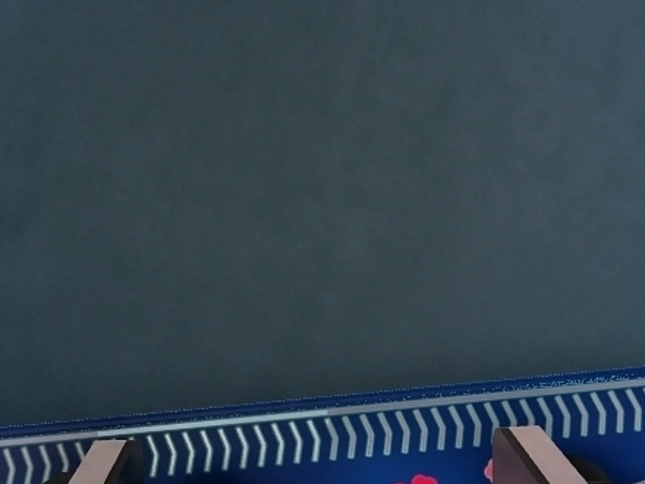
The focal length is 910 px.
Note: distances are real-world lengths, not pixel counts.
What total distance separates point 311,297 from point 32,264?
5.8 cm

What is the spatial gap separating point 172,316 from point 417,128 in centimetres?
6.4

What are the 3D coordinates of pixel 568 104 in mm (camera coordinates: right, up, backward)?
(50, 28, -184)

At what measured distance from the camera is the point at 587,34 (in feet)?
0.60

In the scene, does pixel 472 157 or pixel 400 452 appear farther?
pixel 472 157

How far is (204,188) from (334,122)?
0.03m

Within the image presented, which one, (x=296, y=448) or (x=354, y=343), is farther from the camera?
(x=354, y=343)

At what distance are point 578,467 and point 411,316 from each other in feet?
0.19

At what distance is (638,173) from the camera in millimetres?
187

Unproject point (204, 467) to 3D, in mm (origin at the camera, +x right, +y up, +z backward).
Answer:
(-20, -39, -156)

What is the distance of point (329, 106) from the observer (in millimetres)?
183

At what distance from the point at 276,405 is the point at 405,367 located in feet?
0.14

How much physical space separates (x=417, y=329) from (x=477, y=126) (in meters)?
0.04

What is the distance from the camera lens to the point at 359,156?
185 mm

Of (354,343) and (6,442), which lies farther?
(354,343)

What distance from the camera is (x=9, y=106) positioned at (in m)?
0.18

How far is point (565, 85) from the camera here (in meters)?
0.18

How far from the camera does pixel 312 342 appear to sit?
0.627 feet

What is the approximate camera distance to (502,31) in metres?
0.18

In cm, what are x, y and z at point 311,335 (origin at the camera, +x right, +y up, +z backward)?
(-0.2, -2.0, -19.1)

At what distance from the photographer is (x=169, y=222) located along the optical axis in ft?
0.61
